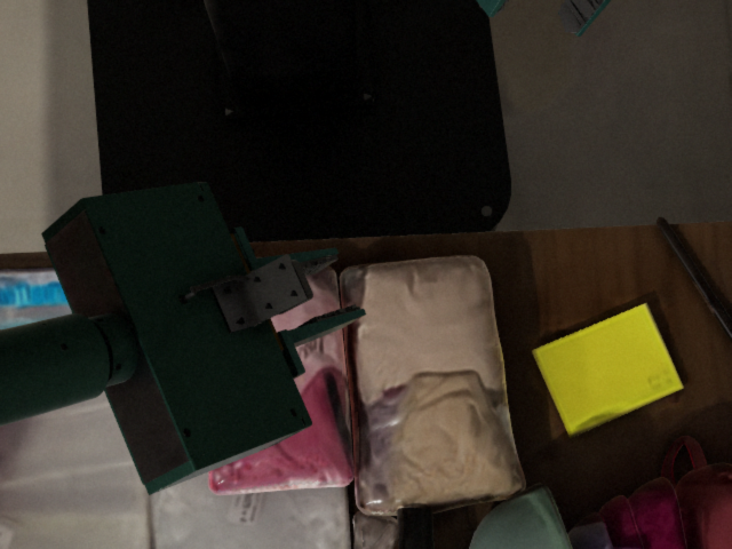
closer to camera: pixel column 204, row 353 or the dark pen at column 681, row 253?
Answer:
Pixel column 204, row 353.
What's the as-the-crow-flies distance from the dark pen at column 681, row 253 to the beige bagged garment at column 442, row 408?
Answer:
246 mm.
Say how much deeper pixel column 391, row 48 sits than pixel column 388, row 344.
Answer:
452 mm.
